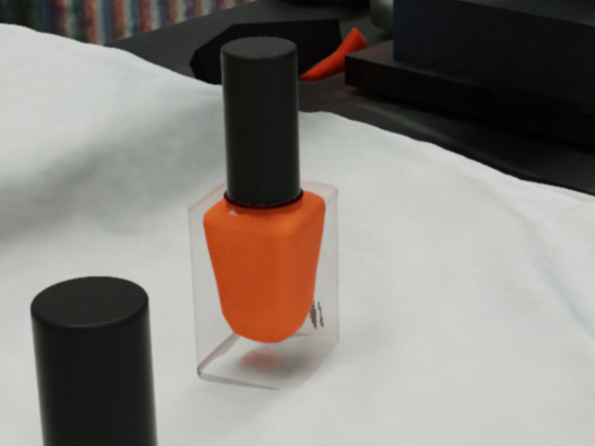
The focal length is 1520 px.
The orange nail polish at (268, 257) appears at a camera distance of 336 mm.
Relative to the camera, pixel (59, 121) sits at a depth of 536 mm.
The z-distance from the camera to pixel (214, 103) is 526 mm.
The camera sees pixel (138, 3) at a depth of 1762 mm.
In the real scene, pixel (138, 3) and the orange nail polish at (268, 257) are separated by 1461 mm, point to point.
